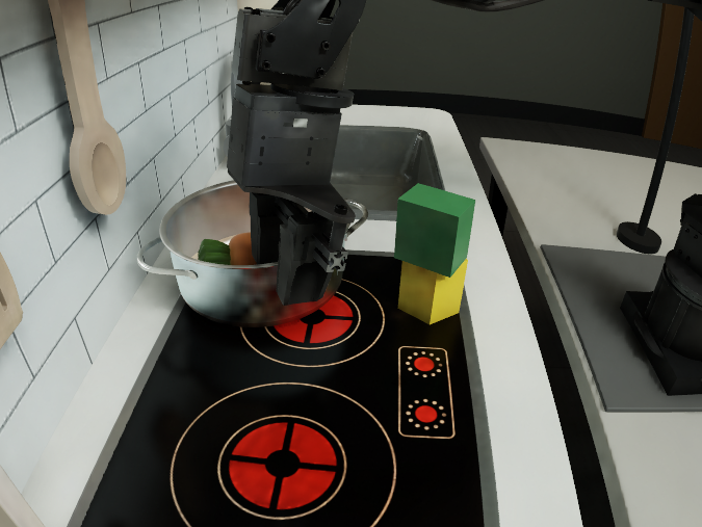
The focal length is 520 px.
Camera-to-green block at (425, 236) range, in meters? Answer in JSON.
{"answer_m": 0.289}
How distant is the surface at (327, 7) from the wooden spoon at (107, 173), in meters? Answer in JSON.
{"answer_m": 0.145}
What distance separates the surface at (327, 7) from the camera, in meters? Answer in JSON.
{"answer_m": 0.238}
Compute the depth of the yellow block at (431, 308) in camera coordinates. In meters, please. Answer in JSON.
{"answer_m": 0.313}
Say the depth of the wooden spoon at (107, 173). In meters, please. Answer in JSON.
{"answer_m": 0.260}
